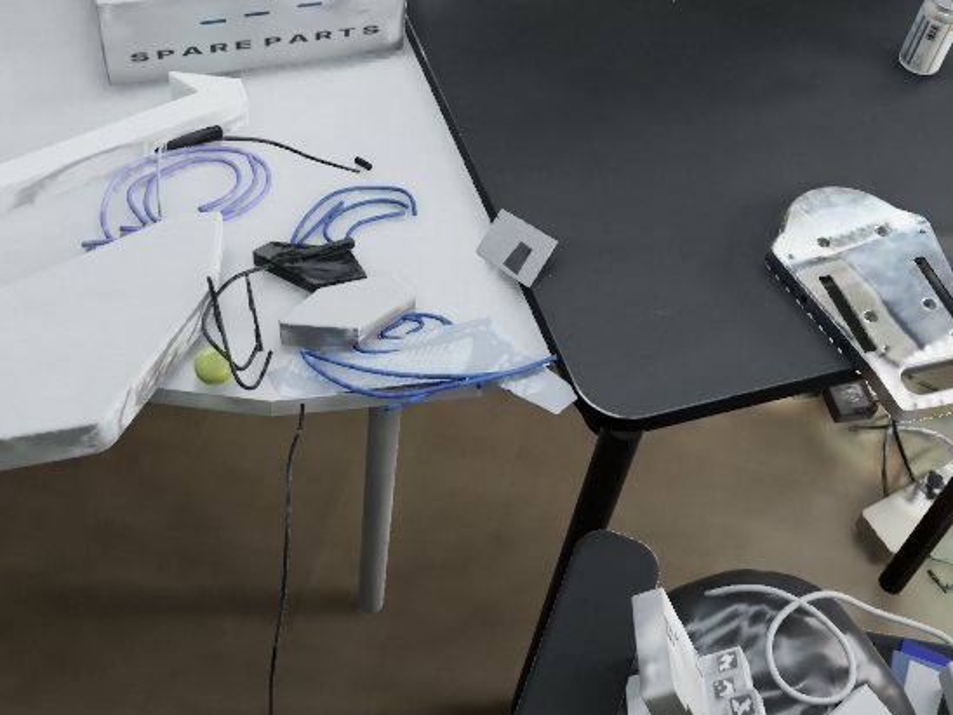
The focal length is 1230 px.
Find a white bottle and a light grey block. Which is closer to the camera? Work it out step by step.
White bottle: at (945, 28), depth ~ 141.7 cm
Light grey block: at (333, 324), depth ~ 112.0 cm
Depths: 112.0 < 141.7
Answer: light grey block
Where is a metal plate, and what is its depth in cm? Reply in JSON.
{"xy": [906, 296], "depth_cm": 121.8}
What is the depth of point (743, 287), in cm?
122.5
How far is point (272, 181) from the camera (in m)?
1.263
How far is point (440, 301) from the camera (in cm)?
119.4
